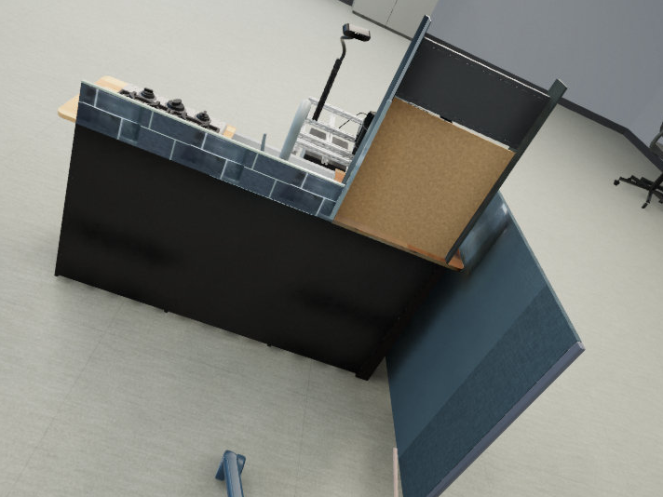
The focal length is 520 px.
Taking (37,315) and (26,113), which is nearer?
(37,315)

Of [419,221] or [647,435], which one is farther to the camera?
[647,435]

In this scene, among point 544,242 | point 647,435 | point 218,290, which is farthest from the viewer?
point 544,242

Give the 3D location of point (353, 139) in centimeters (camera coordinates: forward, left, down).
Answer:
(186.0, -7.9, -39.1)

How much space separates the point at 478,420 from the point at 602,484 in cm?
89.5

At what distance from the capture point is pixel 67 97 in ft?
7.586

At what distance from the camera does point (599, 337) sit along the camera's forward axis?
2.539m

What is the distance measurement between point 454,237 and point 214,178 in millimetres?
642

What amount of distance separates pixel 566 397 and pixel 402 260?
112.1cm

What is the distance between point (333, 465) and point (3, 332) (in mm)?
920

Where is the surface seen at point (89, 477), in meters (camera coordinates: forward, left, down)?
(1.155, 0.528, 0.502)

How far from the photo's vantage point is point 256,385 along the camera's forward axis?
151.7 cm

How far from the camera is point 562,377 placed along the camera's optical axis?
7.073ft

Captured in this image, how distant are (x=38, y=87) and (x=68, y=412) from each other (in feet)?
5.351

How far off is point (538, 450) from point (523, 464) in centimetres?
11.1

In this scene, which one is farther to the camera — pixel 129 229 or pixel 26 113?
pixel 26 113

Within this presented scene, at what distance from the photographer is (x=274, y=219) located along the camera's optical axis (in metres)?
1.375

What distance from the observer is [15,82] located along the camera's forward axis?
2240mm

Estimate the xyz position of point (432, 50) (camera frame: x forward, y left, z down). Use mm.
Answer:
(1112, -217, -424)

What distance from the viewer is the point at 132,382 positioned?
137.3 cm

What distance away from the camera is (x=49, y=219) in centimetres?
170.5

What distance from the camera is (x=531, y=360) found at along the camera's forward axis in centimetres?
109.7

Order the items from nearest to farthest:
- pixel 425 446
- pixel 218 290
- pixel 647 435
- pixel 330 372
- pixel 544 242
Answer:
pixel 425 446 → pixel 218 290 → pixel 330 372 → pixel 647 435 → pixel 544 242
